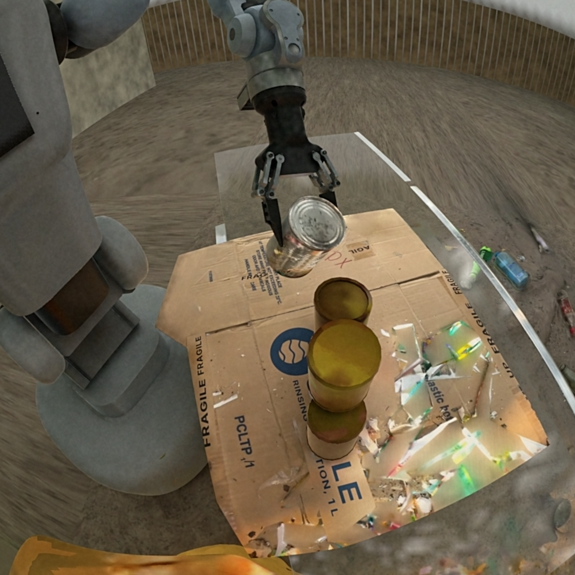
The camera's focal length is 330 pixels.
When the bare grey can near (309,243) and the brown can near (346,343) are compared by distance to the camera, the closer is the brown can.
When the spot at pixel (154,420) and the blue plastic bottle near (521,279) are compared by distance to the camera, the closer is the spot at pixel (154,420).
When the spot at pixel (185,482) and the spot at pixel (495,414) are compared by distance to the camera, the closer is the spot at pixel (495,414).
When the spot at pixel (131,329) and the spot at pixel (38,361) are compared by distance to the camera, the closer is the spot at pixel (38,361).
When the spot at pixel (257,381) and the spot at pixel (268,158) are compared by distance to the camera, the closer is the spot at pixel (268,158).
